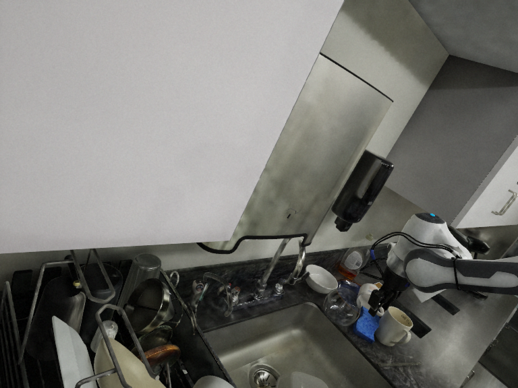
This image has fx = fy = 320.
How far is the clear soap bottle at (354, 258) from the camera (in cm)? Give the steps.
True size ≈ 19.8 cm
Opposite edges: (344, 276), (367, 239)
Size in pixels = √((367 − 344)² + (276 − 239)²) = 44 px
Distance from the camera = focal length × true size / size in pixels = 320 × 19.8 / 44 = 144.0 cm
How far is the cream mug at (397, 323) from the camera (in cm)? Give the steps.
True size ≈ 12.9 cm
Opposite edges: (387, 345), (403, 312)
Size in pixels = √((403 − 387)² + (345 − 312)²) = 37 px
Distance from the camera = focal length × true size / size in pixels = 320 × 12.9 / 37 = 111.6 cm
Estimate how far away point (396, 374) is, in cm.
100.8
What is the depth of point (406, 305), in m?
1.454
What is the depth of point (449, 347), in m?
1.292
